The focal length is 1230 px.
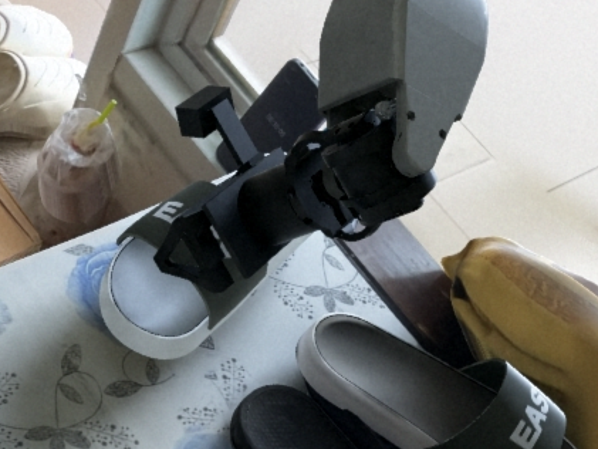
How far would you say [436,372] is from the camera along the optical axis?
1094mm

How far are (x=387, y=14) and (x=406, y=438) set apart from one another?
375mm

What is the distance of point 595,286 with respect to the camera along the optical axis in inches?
47.75

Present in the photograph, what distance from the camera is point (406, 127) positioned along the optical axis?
0.836 m

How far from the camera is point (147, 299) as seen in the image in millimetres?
1010

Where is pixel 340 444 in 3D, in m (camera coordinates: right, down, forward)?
(0.035, 0.183, 1.022)

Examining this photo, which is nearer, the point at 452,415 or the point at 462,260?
the point at 452,415

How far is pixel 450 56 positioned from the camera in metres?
0.875

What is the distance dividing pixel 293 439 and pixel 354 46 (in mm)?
335

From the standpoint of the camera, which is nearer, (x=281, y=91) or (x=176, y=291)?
(x=176, y=291)

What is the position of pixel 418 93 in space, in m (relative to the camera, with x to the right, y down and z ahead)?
(0.081, -0.090, 0.848)

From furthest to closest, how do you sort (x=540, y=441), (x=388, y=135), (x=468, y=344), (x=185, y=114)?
(x=468, y=344) → (x=540, y=441) → (x=185, y=114) → (x=388, y=135)

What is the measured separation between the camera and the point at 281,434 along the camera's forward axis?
1.012 m

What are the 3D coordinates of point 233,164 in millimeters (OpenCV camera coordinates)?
(-78, -72, 1475)

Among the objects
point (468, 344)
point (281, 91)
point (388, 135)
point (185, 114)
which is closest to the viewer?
point (388, 135)

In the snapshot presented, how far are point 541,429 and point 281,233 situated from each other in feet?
0.959

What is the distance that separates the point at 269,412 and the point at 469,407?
0.190 metres

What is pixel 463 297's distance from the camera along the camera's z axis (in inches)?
44.39

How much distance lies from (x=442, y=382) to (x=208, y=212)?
0.302m

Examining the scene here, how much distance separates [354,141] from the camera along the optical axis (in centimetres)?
84.8

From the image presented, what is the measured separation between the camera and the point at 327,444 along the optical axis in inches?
40.18

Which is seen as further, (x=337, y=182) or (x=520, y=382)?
(x=520, y=382)

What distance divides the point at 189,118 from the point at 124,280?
163 millimetres
